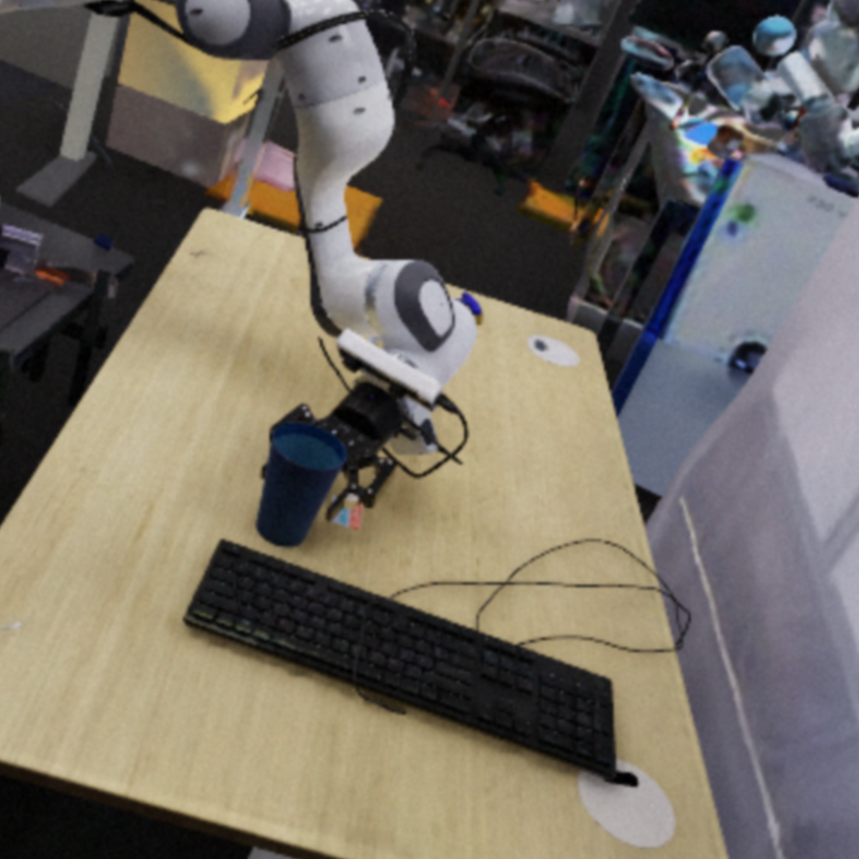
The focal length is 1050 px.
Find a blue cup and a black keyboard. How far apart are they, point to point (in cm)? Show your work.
Blue cup: pixel (306, 472), depth ≈ 110.4 cm
Black keyboard: pixel (316, 624), depth ≈ 104.9 cm
Gap across the image ≈ 14.6 cm
Depth gap = 110.4 - 104.9 = 5.5 cm
Distance = sqrt(gap across the image^2 + depth gap^2) = sqrt(14.6^2 + 5.5^2) = 15.6 cm
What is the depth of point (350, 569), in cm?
117.4
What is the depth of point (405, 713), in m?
1.012
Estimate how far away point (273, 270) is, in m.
1.774
